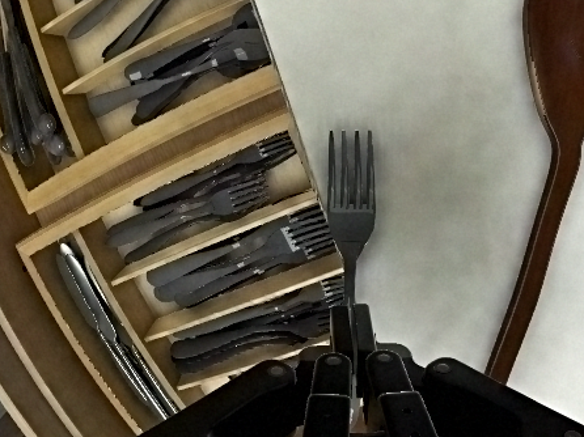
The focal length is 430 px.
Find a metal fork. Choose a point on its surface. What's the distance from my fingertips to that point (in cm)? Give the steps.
Where the fingertips would meet: pixel (350, 323), depth ≈ 18.2 cm
Metal fork: pixel (345, 220), depth ≈ 20.0 cm
Forward = object depth - fingertip depth = 20.0 - 18.2 = 1.8 cm
Right of the fingertips ≈ -0.1 cm
Down from the fingertips ≈ -4.5 cm
Straight-line distance = √(forward² + right² + down²) = √(1.8² + (-0.1)² + (-4.5)²) = 4.8 cm
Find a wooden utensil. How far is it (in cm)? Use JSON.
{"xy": [561, 15], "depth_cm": 16.1}
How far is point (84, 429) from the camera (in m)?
0.391
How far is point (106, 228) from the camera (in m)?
0.412
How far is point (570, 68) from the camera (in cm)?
17.0
